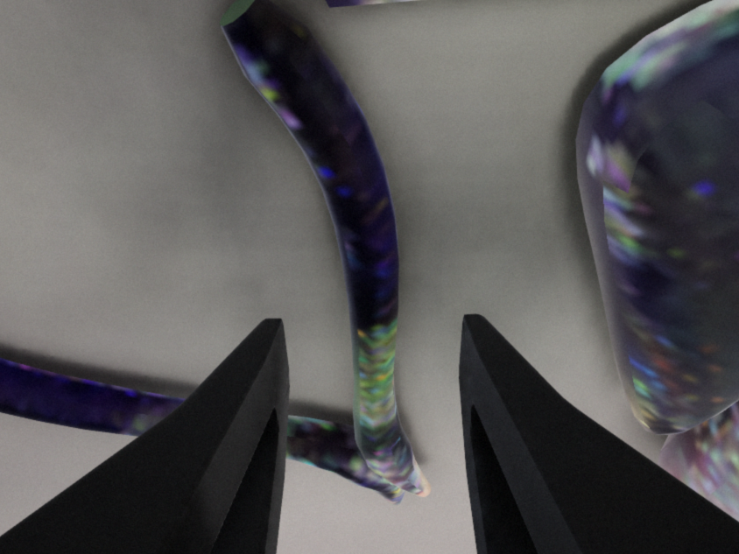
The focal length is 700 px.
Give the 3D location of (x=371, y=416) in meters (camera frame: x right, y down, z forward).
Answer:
(0.001, 0.031, 0.158)

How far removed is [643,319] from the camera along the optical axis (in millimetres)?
120

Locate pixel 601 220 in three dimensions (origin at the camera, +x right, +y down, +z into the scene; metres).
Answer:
(0.036, -0.009, 0.110)

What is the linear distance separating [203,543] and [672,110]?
76 mm

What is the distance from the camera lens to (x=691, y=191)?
0.306 ft

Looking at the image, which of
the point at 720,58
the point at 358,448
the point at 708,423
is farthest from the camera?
the point at 358,448

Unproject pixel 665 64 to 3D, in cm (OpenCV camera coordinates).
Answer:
(3.9, -2.8, 9.2)

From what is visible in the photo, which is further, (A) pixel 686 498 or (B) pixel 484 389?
(B) pixel 484 389

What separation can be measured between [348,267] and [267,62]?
0.041 metres

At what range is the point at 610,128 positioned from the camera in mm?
98

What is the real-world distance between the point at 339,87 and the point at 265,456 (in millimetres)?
55

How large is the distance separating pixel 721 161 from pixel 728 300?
0.091 feet

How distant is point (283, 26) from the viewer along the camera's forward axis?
92mm

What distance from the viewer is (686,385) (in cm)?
12.8

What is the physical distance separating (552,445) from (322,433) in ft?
0.354

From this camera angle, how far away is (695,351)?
0.119m

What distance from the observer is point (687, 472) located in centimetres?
15.0

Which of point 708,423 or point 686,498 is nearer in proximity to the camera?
point 686,498

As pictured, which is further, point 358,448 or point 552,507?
point 358,448

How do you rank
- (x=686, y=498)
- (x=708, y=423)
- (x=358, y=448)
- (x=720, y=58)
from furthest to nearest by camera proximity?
1. (x=358, y=448)
2. (x=708, y=423)
3. (x=720, y=58)
4. (x=686, y=498)

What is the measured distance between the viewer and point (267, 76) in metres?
0.094

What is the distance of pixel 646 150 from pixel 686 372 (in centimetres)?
5.0

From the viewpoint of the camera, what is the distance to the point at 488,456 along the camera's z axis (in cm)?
10.3
